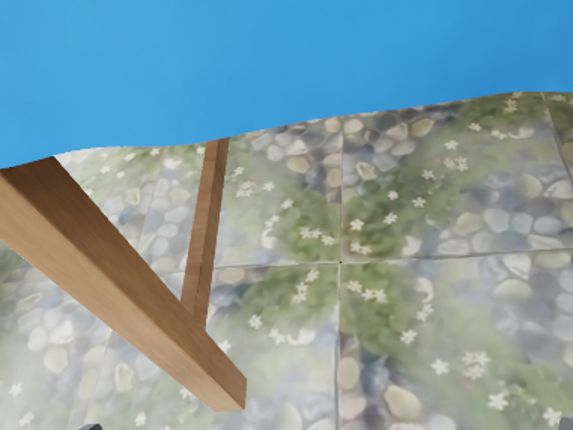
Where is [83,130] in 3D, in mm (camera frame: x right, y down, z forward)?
(-68, -28, 170)

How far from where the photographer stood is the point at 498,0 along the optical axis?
13.5cm

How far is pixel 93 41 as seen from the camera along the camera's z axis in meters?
0.145

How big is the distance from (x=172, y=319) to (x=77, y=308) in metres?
0.468

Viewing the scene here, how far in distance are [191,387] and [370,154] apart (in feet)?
1.891

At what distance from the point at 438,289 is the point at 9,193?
2.026ft

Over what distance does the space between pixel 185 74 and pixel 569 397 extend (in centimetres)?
68.1

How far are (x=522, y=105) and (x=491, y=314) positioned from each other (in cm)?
48.0

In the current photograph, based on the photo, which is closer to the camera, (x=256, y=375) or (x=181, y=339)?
(x=181, y=339)

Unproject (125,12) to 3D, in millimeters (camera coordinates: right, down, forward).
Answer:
(-43, -54, 138)

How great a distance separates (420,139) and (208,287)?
54.8cm

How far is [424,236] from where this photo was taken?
820 millimetres

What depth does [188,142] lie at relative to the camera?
0.550ft

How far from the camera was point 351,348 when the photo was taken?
2.373ft

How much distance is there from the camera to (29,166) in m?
0.339

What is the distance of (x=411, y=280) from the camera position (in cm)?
77.3

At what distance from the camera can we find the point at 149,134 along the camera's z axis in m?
0.167

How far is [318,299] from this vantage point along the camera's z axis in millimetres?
790

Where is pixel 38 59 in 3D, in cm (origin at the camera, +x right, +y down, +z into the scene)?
(-7.3, -4.5, 15.1)
